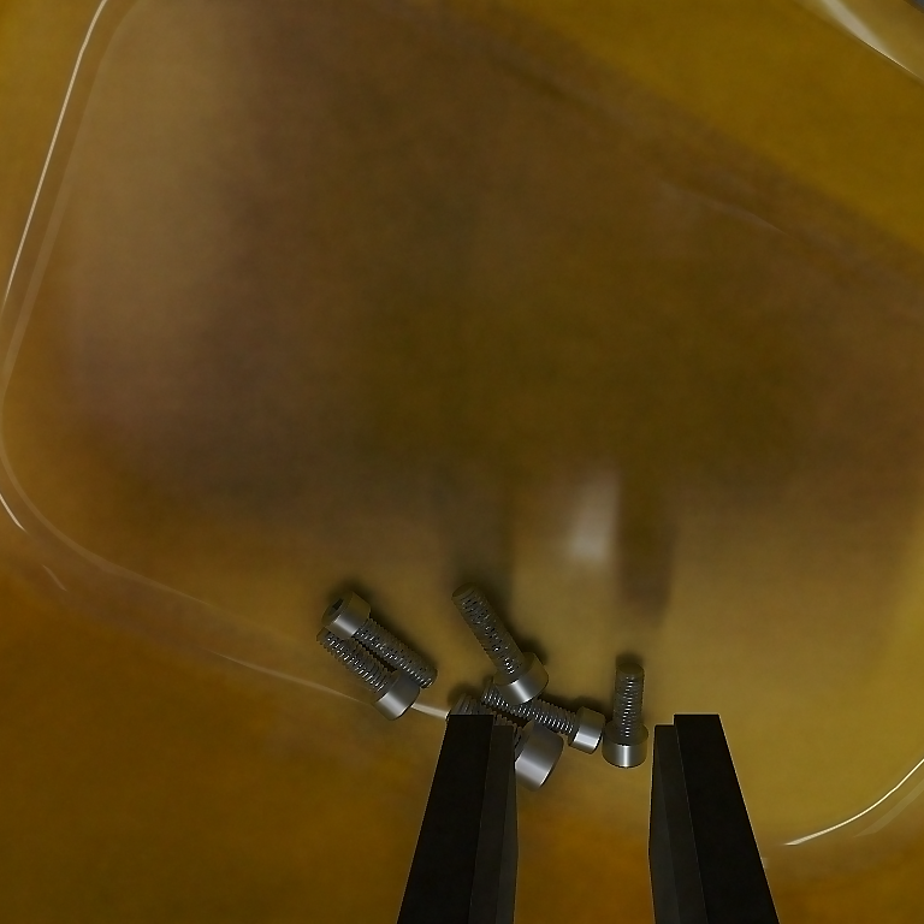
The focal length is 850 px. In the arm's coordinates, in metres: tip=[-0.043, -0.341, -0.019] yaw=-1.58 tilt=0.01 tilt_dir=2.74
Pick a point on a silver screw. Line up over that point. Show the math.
Silver screw: at (615, 748)
Spot straight below the gripper: (581, 620)
Error right in the picture ≈ 0.007 m
Error up in the picture ≈ -0.025 m
Picture right, in the arm's axes = (cos(yaw), sin(yaw)) = (cos(-1.58), sin(-1.58)) = (-0.009, -1.000)
Picture up, in the arm's axes = (-sin(yaw), cos(yaw)) = (1.000, -0.009)
Move = error right * picture right + error up * picture up = 0.007 * (-0.009, -1.000) + (-0.025) * (1.000, -0.009) = (-0.025, -0.007) m
Target = tip + move = (-0.043, -0.341) + (-0.025, -0.007) = (-0.068, -0.348) m
Length of the move = sqrt((-0.025)^2 + (-0.007)^2) = 0.026 m
Lined up already (within 0.02 m)? 0.026 >= 0.02, so no
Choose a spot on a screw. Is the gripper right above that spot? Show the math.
Screw: at (384, 688)
Spot straight below the gripper: (581, 620)
Error right in the picture ≈ -0.040 m
Error up in the picture ≈ -0.012 m
Picture right, in the arm's axes = (cos(yaw), sin(yaw)) = (cos(-1.58), sin(-1.58)) = (-0.009, -1.000)
Picture up, in the arm's axes = (-sin(yaw), cos(yaw)) = (1.000, -0.009)
Move = error right * picture right + error up * picture up = -0.040 * (-0.009, -1.000) + (-0.012) * (1.000, -0.009) = (-0.012, 0.040) m
Target = tip + move = (-0.043, -0.341) + (-0.012, 0.040) = (-0.055, -0.301) m
Length of the move = sqrt((-0.012)^2 + 0.040^2) = 0.042 m
Lined up (within 0.02 m)? 0.042 >= 0.02, so no
